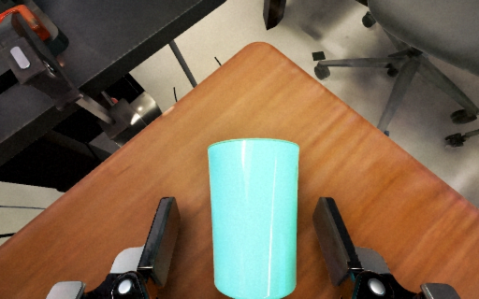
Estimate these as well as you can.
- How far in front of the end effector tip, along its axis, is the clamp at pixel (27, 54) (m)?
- 0.048 m
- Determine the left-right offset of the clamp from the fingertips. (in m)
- 0.128 m to the left
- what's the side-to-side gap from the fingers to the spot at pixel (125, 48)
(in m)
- 0.100 m to the left
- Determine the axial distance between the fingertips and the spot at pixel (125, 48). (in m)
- 0.111 m
